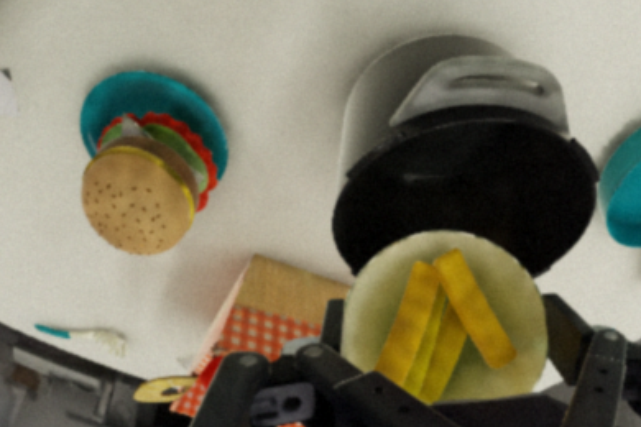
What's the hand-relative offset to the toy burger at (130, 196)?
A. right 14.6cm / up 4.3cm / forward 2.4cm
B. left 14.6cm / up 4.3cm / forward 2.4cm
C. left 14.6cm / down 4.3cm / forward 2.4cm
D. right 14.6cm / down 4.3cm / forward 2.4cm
B. left 14.6cm / up 4.3cm / forward 2.4cm
